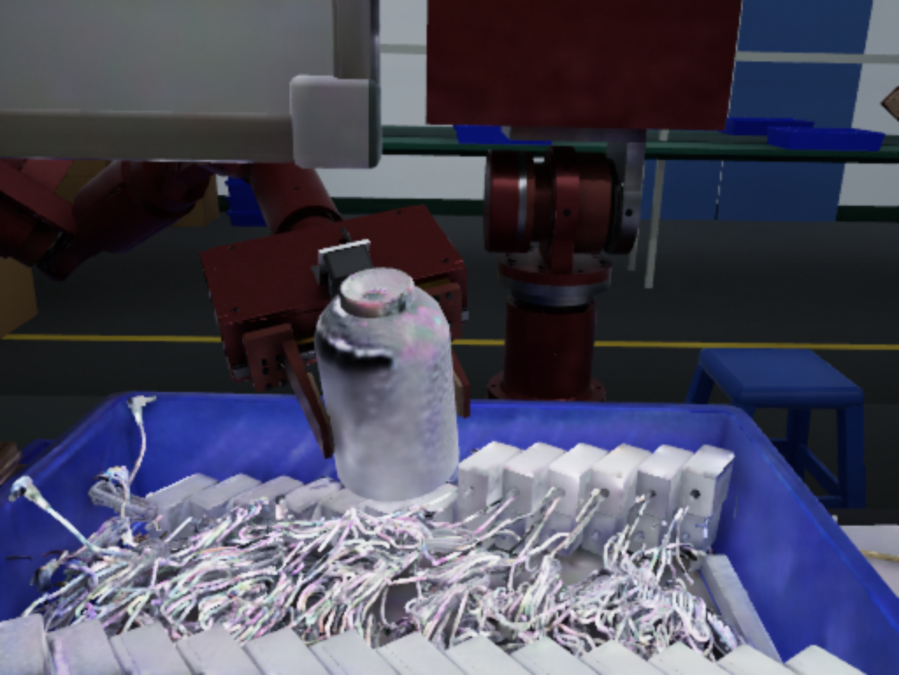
width of the bottle at pixel (415, 417):
6.3 centimeters
